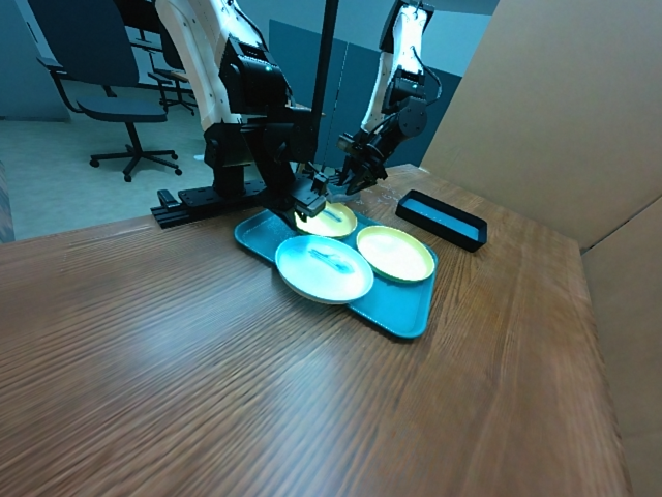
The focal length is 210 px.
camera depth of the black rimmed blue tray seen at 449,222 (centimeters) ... 71.1
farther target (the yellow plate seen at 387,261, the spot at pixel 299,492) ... yellow plate seen at 387,261
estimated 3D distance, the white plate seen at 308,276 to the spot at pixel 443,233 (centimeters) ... 45.0
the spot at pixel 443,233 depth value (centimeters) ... 61.9
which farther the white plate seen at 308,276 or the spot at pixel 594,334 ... spot at pixel 594,334
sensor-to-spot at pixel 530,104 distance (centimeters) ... 83.5
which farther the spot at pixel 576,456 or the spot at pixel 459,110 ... spot at pixel 459,110
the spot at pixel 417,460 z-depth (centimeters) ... 23.7
